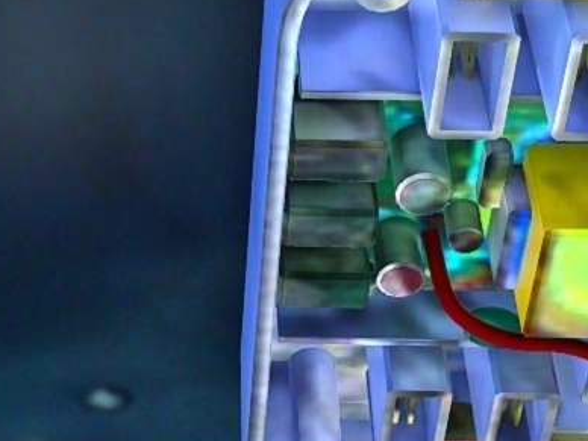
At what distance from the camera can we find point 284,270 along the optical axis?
194 millimetres

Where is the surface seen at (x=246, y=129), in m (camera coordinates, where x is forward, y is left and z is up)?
(0.206, 0.006, 0.011)

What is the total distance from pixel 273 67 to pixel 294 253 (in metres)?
0.034

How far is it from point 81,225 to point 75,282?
0.010 metres

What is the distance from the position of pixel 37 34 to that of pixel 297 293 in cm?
4.1

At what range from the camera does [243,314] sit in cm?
22.1

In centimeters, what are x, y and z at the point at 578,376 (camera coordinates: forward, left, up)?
(22.2, -3.4, -1.9)

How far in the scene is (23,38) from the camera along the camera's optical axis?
196 mm

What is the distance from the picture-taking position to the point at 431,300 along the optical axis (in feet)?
0.695

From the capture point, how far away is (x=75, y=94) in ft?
0.661

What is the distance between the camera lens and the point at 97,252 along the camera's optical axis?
0.717ft

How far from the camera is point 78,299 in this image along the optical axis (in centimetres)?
22.4

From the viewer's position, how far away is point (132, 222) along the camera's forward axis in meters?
0.215

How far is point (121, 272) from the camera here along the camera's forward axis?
0.221 meters

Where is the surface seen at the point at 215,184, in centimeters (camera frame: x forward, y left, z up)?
(21.2, 0.9, 0.4)
